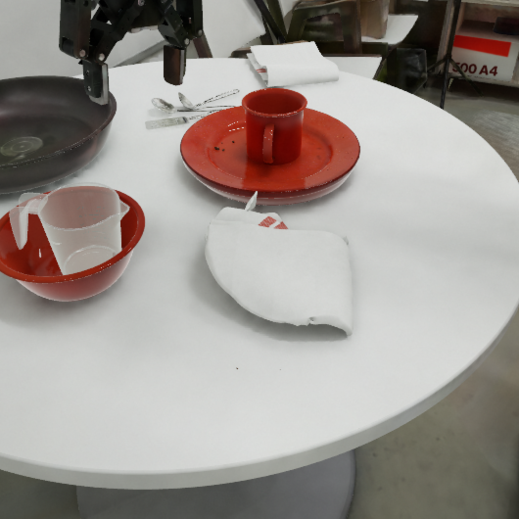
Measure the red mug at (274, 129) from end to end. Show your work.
Physical size ≈ 11.6 cm
Edge pixels: (274, 88), (274, 165)
Size in pixels = 165 - 88 = 77 px
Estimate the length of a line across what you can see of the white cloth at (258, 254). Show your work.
Physical size ≈ 17.3 cm
Edge pixels: (206, 228), (353, 301)
Size in pixels = √((353 - 206)² + (301 - 228)²) = 164 px
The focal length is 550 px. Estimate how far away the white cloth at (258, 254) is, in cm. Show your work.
Depth = focal length × physical size / size in pixels = 550 × 17.3 / 164 = 58.0 cm
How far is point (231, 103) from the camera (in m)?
0.993
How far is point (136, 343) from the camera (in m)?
0.541
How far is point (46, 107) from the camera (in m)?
0.961
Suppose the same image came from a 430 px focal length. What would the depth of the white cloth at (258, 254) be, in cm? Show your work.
Depth = focal length × physical size / size in pixels = 430 × 17.3 / 164 = 45.4 cm
